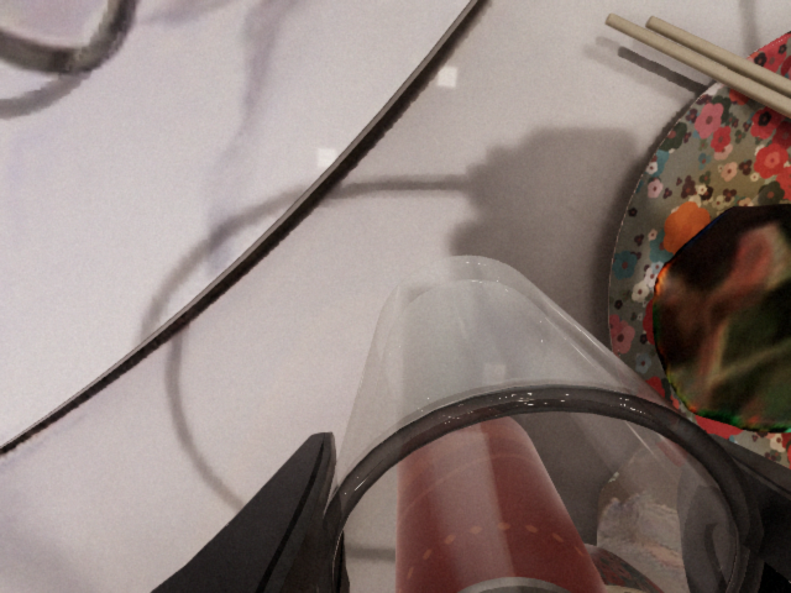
What's the lateral misalignment of the beige chopstick at x=750, y=67 relative to the jaws?
right 11.2 centimeters
Work out whether, in its camera frame, the gripper shifts up or down to point straight at the beige chopstick at x=750, y=67.
up
How far should I advance the hand so its fingertips are level with the beige chopstick at x=750, y=67?
15.4 centimeters
